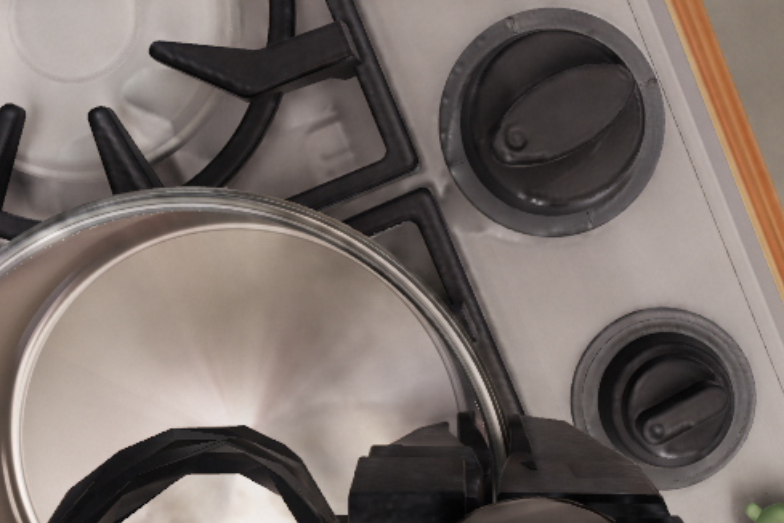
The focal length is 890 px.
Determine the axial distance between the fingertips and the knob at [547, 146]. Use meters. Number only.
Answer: 0.068
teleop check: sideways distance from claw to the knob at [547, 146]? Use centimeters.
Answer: right by 1.6
